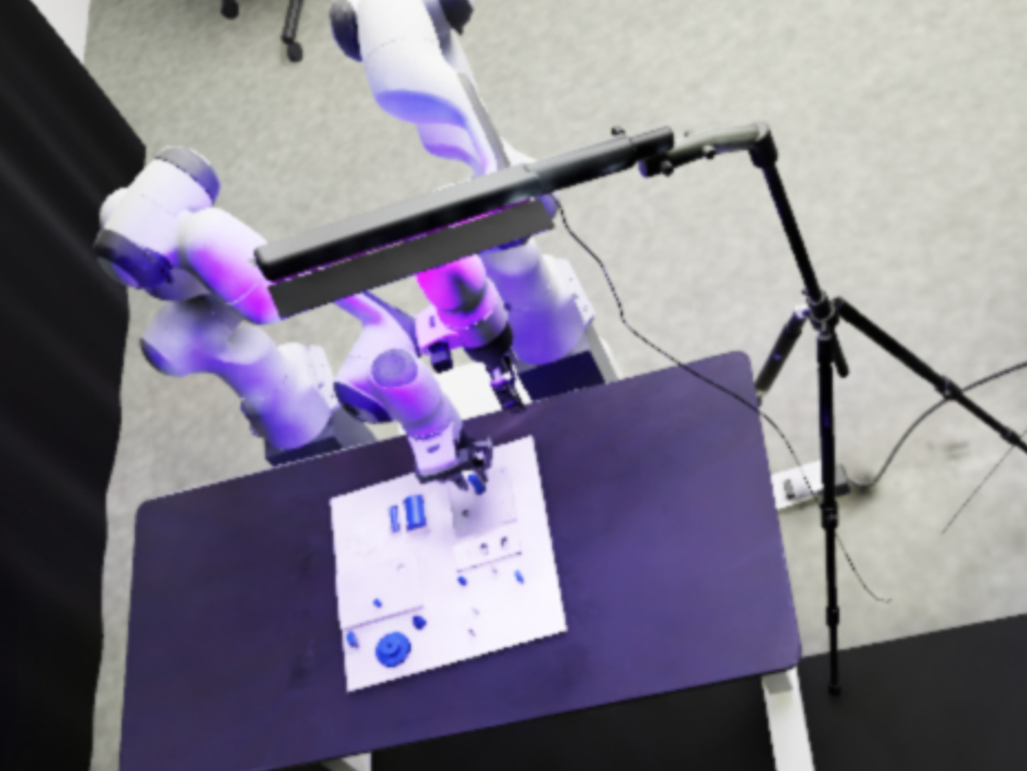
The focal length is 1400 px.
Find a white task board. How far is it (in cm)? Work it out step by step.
Pixel: (500, 608)
Opposite edges: (338, 593), (549, 533)
Size in the image = sqrt((549 - 338)^2 + (593 - 533)^2) = 219 px
Real size ≈ 38.1 cm
Distance = focal length * real size / size in the image = 1400 * 38.1 / 219 = 243.6 cm
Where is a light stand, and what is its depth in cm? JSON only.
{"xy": [568, 166], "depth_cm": 178.8}
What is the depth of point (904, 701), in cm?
280.4
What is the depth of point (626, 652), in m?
2.211
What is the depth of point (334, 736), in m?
2.313
